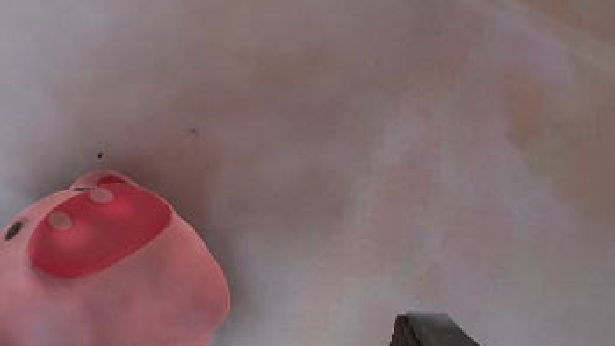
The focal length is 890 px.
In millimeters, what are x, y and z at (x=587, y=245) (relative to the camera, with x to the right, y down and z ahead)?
(43, 11, 149)

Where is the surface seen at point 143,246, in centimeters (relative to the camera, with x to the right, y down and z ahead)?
(-1.9, 0.8, 10.1)

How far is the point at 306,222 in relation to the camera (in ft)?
0.459

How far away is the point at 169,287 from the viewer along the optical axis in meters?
0.106

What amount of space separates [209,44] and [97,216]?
1.41 inches

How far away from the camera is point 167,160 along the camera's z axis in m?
0.133

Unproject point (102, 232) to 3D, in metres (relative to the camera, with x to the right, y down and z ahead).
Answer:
(-0.024, 0.007, 0.101)

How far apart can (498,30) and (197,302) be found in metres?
0.059

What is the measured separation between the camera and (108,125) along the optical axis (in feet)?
0.425

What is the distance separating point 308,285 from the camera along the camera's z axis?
0.472 feet

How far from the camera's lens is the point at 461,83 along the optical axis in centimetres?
13.6

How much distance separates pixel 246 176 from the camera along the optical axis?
5.35 inches

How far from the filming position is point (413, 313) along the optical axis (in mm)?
96

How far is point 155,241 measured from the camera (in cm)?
10.2
